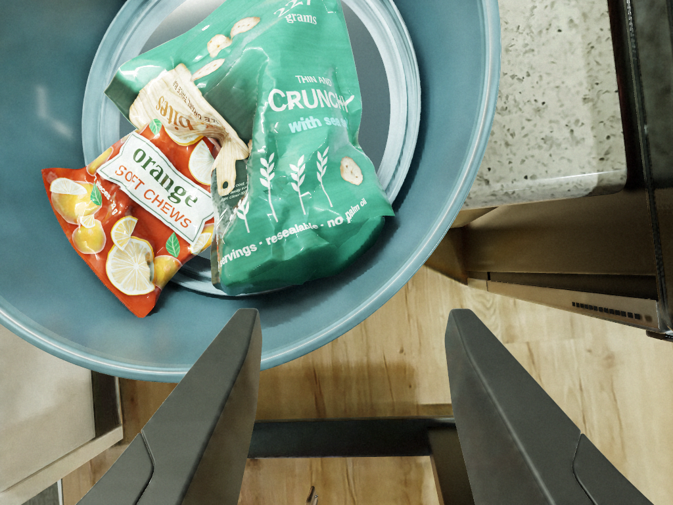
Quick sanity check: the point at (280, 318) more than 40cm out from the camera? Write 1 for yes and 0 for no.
0
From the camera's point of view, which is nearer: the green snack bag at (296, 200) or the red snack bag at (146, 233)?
the green snack bag
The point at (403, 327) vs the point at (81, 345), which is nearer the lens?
the point at (81, 345)
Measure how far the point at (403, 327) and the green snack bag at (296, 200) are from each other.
99.5cm
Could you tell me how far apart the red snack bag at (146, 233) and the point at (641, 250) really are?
31.6cm
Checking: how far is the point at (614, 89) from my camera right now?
33.5cm
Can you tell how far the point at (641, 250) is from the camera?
33.5cm
